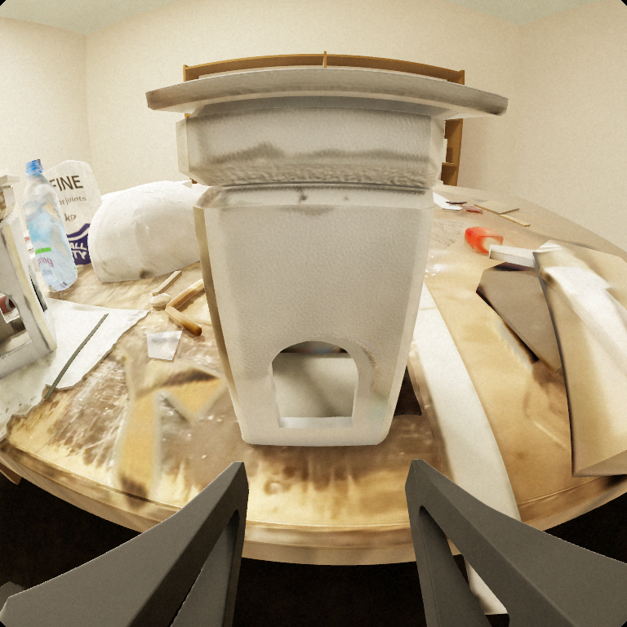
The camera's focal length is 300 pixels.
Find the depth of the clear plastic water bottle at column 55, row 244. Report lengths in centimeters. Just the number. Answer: 35.8
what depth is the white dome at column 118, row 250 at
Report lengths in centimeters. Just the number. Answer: 38.5
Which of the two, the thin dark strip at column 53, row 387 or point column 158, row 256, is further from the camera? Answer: point column 158, row 256
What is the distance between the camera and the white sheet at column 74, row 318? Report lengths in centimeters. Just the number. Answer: 31.7
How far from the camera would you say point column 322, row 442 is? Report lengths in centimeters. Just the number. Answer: 18.9
